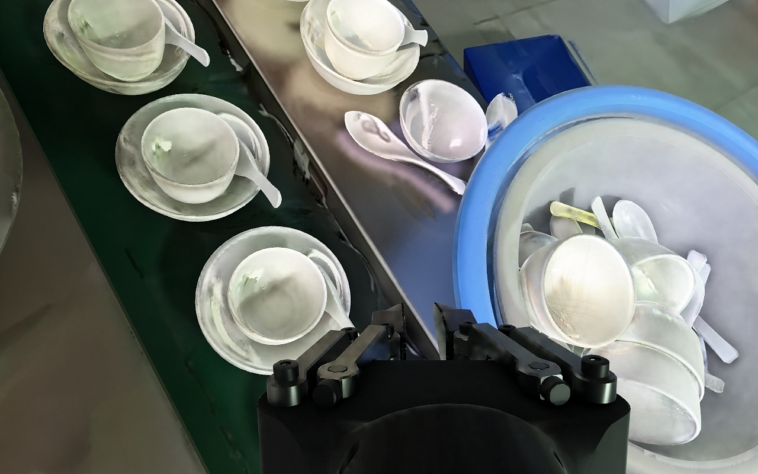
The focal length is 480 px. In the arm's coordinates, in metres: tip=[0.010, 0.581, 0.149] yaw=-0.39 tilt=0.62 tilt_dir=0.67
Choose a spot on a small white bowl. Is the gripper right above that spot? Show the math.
Small white bowl: at (444, 116)
Going straight down, the gripper lands at: (356, 347)
Offset right in the picture ≈ 0.092 m
Offset up in the picture ≈ 0.232 m
Picture right, in the arm's axes = (cos(yaw), sin(yaw)) = (cos(-0.39), sin(-0.39)) = (0.925, -0.380)
Picture up, in the arm's axes = (-sin(yaw), cos(yaw)) = (0.380, 0.925)
Move = offset right * picture right + offset up * picture up = 0.092 * (0.925, -0.380) + 0.232 * (0.380, 0.925) = (0.173, 0.180) m
New position = tip + move = (0.010, 0.581) + (0.173, 0.180) = (0.183, 0.761) m
Length of the move = sqrt(0.173^2 + 0.180^2) = 0.250 m
Lined up (within 0.02 m)? 0.250 >= 0.02, so no
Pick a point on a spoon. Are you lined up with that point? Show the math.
Spoon: at (728, 351)
Going straight down, the gripper lands at: (356, 347)
Offset right in the picture ≈ 0.317 m
Offset up in the picture ≈ 0.004 m
Picture right, in the arm's axes = (cos(yaw), sin(yaw)) = (cos(-0.39), sin(-0.39)) = (0.925, -0.380)
Picture up, in the arm's axes = (-sin(yaw), cos(yaw)) = (0.380, 0.925)
Move = offset right * picture right + offset up * picture up = 0.317 * (0.925, -0.380) + 0.004 * (0.380, 0.925) = (0.295, -0.117) m
New position = tip + move = (0.010, 0.581) + (0.295, -0.117) = (0.305, 0.464) m
Length of the move = sqrt(0.295^2 + (-0.117)^2) = 0.317 m
Lined up (within 0.02 m)? 0.317 >= 0.02, so no
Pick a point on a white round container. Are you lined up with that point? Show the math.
White round container: at (646, 320)
Going straight down, the gripper lands at: (356, 347)
Offset right in the picture ≈ 0.189 m
Offset up in the picture ≈ 0.014 m
Picture right, in the arm's axes = (cos(yaw), sin(yaw)) = (cos(-0.39), sin(-0.39)) = (0.925, -0.380)
Picture up, in the arm's axes = (-sin(yaw), cos(yaw)) = (0.380, 0.925)
Move = offset right * picture right + offset up * picture up = 0.189 * (0.925, -0.380) + 0.014 * (0.380, 0.925) = (0.180, -0.059) m
New position = tip + move = (0.010, 0.581) + (0.180, -0.059) = (0.190, 0.522) m
Length of the move = sqrt(0.180^2 + (-0.059)^2) = 0.189 m
Lined up (within 0.02 m)? 0.189 >= 0.02, so no
